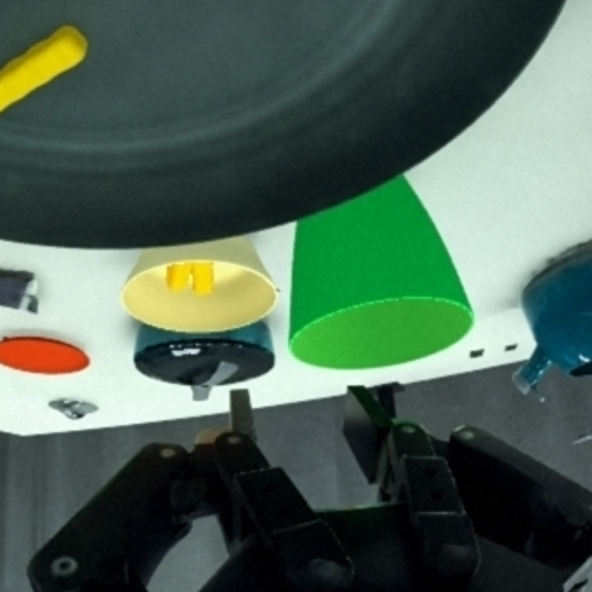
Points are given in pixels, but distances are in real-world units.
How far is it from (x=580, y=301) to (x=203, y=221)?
0.848ft

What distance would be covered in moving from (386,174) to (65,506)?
148.9 cm

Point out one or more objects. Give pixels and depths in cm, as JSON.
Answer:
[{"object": "dark crumpled rectangle", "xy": [14, 294], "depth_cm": 25.3}, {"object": "green cup", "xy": [358, 271], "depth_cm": 15.2}]

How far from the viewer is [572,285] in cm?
27.7

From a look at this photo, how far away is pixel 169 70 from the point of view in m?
0.133

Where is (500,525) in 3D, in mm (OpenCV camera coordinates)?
(61, 60, 105)

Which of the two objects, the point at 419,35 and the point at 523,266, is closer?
the point at 419,35

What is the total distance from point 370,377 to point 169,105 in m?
0.434

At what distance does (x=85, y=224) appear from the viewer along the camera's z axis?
169mm

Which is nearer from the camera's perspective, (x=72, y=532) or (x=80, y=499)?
(x=72, y=532)

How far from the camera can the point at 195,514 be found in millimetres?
109

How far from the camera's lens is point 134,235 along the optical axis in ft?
0.575

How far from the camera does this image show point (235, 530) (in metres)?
0.098

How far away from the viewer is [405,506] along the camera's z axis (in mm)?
96

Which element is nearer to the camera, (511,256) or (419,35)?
(419,35)

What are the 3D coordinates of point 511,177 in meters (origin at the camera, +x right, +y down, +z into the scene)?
(0.116, -0.063, 0.213)

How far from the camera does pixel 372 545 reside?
81 mm

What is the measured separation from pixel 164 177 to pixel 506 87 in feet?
0.431
